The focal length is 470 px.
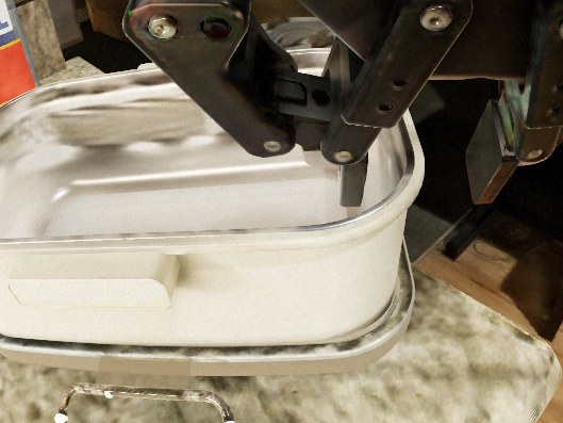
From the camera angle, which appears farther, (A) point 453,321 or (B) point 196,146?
(B) point 196,146

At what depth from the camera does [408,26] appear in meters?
0.07

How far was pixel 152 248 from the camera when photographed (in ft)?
0.38

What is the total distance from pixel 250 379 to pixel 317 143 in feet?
0.29

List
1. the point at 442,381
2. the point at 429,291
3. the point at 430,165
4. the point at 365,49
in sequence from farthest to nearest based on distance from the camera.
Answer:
the point at 430,165 > the point at 429,291 > the point at 442,381 > the point at 365,49

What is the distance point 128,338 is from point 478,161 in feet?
0.44

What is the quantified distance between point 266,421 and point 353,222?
0.08 metres

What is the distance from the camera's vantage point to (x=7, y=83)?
1.083 feet

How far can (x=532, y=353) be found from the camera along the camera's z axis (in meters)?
0.15

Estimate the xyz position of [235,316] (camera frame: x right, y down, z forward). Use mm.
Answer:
(-14, 32, 142)

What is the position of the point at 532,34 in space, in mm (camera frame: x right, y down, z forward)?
(46, -32, 74)

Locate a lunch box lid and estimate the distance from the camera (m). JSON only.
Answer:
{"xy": [121, 377], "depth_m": 0.150}

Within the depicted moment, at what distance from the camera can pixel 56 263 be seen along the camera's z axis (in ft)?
0.38

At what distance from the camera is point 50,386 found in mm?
166

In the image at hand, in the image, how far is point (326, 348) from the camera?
151mm

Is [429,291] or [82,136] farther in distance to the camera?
[82,136]

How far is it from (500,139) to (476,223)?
1282 mm

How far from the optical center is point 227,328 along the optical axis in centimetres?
14.7
